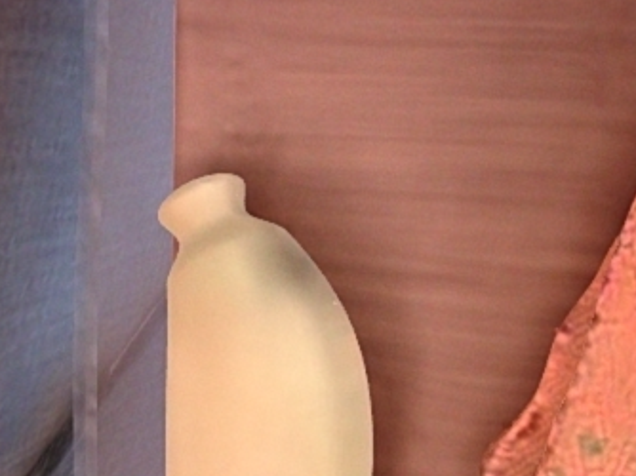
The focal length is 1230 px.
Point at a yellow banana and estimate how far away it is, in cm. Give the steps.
Location: (275, 416)
Edge pixels: (167, 376), (365, 374)
Apparent size = √((365 − 167)² + (376 − 374)²) = 198 px
Real size ≈ 3.1 cm
Distance = focal length × real size ÷ apparent size = 1230 × 3.1 ÷ 198 = 19.3 cm
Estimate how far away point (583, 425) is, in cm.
19.7
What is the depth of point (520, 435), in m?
0.204
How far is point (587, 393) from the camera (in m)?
0.197
